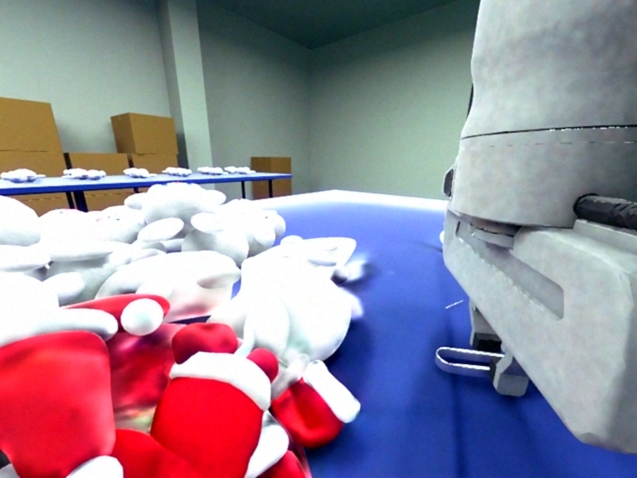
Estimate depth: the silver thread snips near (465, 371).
around 193 mm

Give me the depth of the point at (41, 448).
around 76 mm

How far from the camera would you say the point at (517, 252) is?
around 145 mm

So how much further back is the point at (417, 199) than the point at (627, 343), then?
around 1040 mm

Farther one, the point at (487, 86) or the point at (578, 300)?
the point at (487, 86)

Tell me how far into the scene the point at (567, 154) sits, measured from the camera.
around 119 mm

